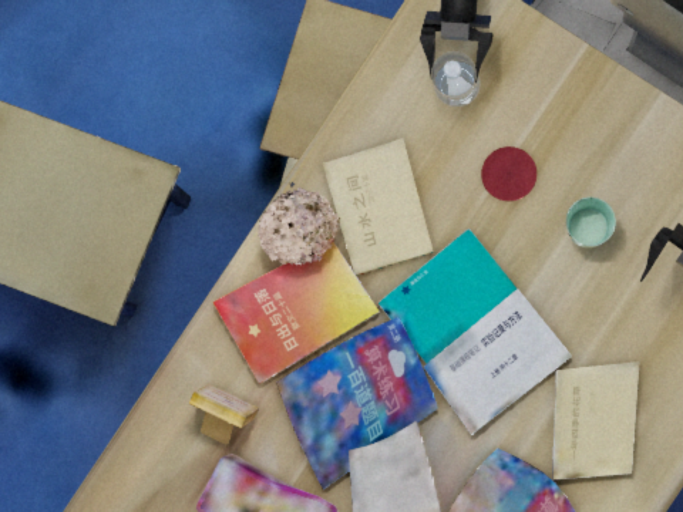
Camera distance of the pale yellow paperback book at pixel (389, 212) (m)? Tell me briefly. It's about 4.57 metres away.
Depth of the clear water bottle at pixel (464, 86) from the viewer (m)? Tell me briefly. About 4.38 metres from the camera.
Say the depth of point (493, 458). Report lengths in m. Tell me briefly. Close to 4.54 metres.
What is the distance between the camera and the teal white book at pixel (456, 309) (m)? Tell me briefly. It's 4.55 metres away.
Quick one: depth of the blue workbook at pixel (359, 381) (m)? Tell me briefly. 4.54 metres, roughly.
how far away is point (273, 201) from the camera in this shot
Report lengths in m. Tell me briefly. Around 4.49 metres.
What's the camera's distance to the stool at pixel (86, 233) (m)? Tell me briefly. Estimated at 4.90 metres.
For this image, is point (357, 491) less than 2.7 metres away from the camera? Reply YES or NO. NO
